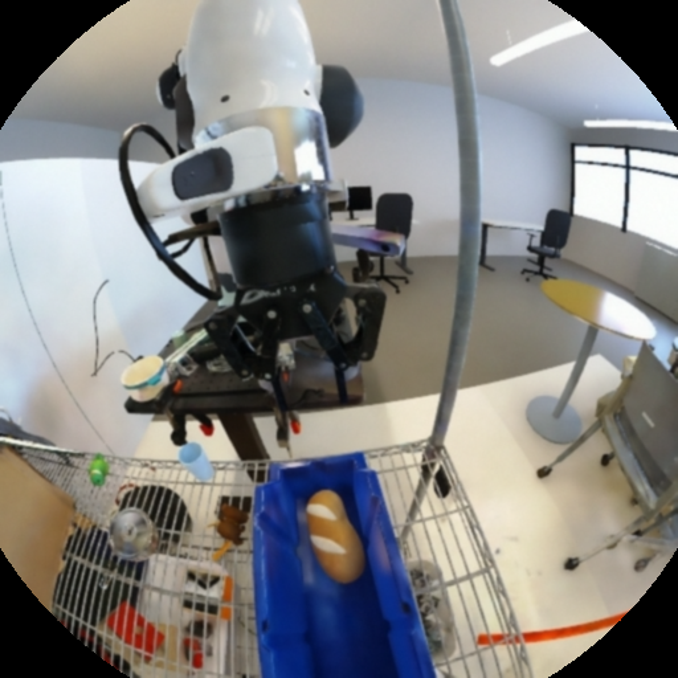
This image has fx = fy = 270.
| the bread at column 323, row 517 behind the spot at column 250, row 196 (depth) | 0.16 meters |
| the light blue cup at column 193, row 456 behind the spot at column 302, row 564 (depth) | 0.13 meters |
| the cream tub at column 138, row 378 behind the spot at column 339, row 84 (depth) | 0.43 meters |
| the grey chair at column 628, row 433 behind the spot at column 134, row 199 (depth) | 0.50 meters |
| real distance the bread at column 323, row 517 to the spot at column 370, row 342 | 0.24 meters |
